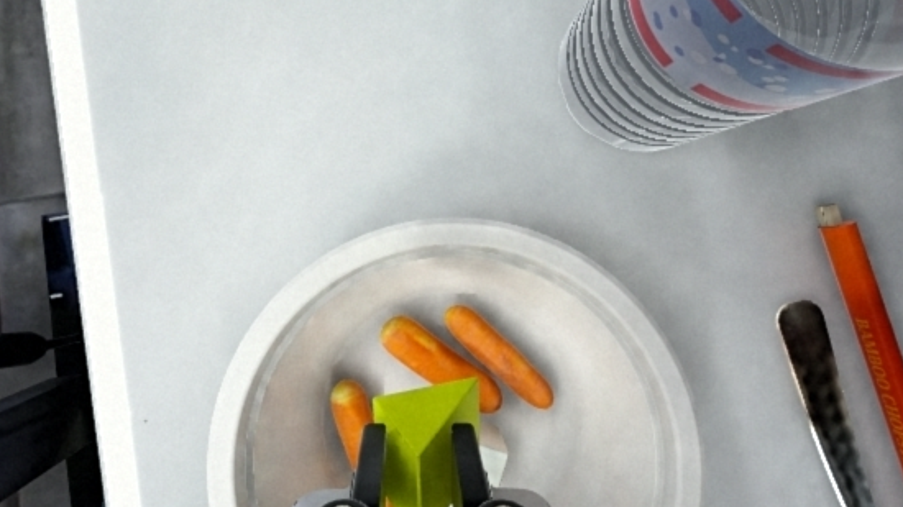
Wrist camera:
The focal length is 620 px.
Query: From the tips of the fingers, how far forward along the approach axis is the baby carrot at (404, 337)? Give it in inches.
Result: 2.7 in
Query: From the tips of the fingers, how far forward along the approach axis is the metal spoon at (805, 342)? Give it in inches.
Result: 3.2 in
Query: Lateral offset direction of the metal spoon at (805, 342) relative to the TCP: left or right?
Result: right
